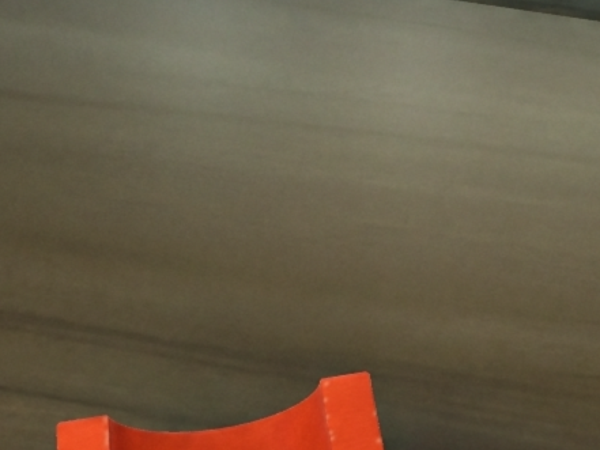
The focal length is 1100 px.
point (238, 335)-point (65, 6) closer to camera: Point (238, 335).
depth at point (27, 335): 12.6 inches.
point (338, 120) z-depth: 14.0 inches.
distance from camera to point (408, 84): 14.2 inches.
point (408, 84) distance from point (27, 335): 5.6 inches.
